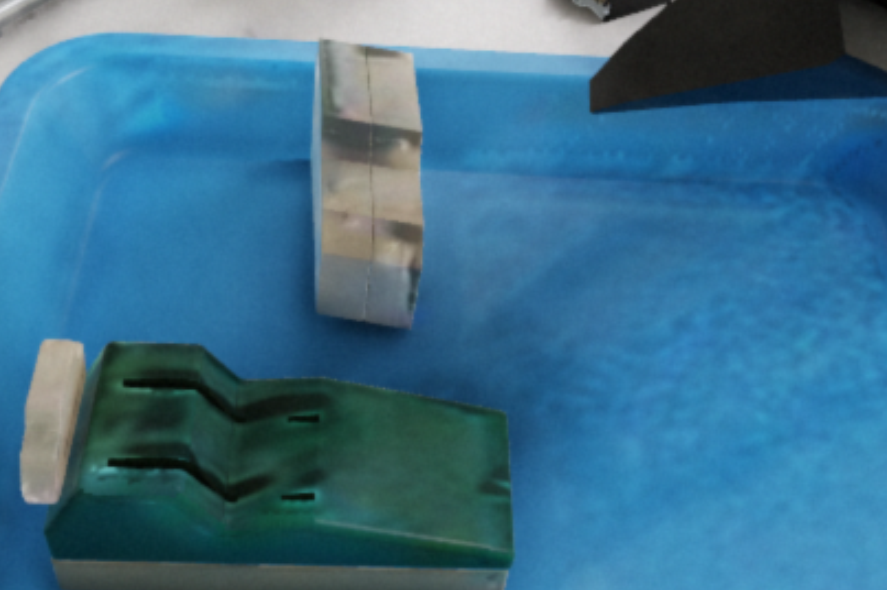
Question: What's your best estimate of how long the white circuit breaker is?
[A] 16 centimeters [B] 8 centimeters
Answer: [B] 8 centimeters

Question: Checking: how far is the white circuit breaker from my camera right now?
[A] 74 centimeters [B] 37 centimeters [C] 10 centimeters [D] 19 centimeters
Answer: [B] 37 centimeters

